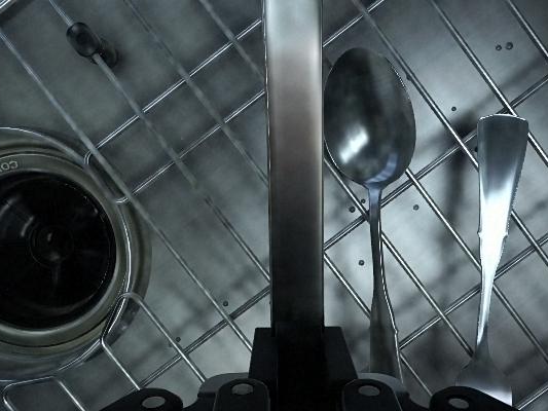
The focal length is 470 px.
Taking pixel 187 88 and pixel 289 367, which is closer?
pixel 289 367

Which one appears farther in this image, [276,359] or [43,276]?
[43,276]

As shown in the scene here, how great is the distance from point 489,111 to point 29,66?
222 millimetres

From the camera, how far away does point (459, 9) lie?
235 mm

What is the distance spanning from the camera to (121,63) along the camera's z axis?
9.45 inches

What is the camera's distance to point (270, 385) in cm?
11.2

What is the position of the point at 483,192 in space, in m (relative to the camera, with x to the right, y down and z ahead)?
(0.096, -0.006, 0.213)

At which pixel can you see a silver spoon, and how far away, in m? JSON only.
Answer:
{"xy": [371, 121], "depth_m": 0.212}

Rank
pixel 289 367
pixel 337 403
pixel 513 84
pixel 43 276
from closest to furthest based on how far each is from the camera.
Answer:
pixel 337 403, pixel 289 367, pixel 513 84, pixel 43 276

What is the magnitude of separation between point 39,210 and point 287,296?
0.665 ft

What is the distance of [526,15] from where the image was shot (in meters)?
0.234

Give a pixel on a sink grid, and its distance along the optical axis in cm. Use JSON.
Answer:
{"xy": [84, 45], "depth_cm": 20.9}

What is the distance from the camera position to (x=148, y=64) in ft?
0.788

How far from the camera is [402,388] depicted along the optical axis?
0.114 metres

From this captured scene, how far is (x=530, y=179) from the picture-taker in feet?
0.793

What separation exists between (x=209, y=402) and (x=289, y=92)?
78mm

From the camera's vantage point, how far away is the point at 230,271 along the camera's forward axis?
0.815 feet

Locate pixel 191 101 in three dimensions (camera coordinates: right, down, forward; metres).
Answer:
(-0.042, -0.054, 0.242)

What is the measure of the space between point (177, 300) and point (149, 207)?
2.03 inches

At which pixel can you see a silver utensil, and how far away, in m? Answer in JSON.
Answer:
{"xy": [495, 186], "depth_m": 0.212}
